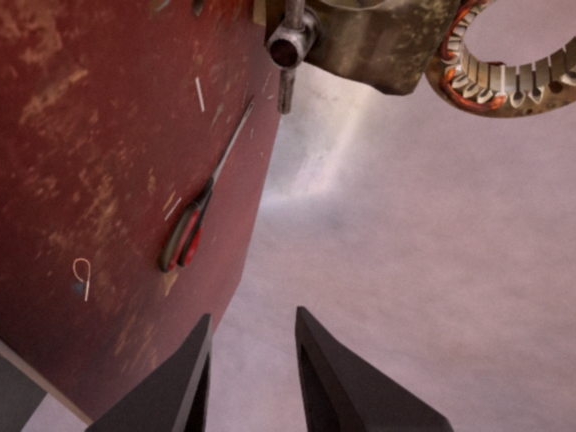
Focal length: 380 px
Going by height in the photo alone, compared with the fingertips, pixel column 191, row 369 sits lower.
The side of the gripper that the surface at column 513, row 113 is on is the right.
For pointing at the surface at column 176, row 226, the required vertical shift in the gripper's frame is down.
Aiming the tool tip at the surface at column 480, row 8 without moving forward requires 177 millimetres right and 116 millimetres up.
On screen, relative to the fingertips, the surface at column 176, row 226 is higher.
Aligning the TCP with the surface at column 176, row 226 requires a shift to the left.
